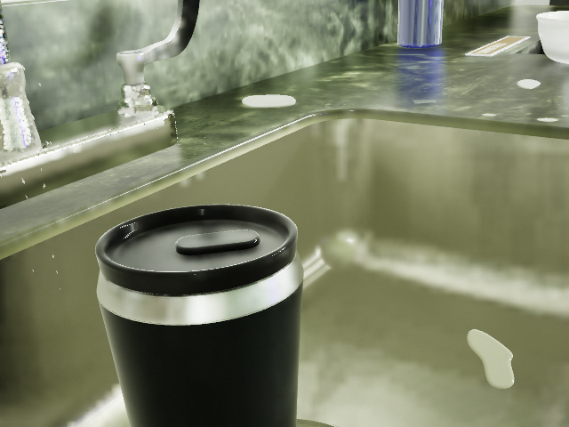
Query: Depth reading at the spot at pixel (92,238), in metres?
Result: 0.366
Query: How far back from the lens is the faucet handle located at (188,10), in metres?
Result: 0.506
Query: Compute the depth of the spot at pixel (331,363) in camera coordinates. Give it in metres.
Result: 0.460
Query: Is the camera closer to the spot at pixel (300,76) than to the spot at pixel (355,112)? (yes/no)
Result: no
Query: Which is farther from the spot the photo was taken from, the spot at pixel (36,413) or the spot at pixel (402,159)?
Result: spot at pixel (402,159)
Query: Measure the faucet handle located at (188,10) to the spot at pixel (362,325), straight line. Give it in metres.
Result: 0.277
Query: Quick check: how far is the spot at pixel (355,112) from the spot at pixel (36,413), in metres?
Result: 0.336
